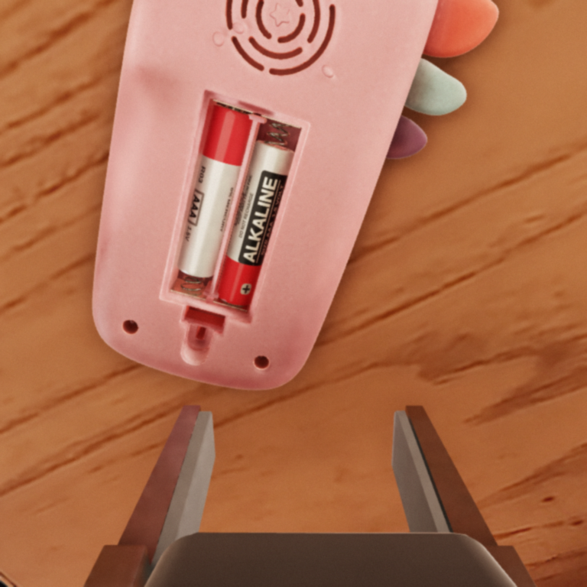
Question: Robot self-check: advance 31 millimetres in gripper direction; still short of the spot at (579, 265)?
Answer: yep

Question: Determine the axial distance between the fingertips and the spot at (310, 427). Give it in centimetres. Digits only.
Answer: 4.5

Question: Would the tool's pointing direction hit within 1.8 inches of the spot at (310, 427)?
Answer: yep

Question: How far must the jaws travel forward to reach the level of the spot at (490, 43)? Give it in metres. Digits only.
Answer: 0.045

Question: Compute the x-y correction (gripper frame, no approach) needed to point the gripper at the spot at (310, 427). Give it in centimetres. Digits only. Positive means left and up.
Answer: (-0.4, -3.3)

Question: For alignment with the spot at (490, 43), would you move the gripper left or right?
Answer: right

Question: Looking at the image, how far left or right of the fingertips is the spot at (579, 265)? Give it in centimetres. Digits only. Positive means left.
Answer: -8.7

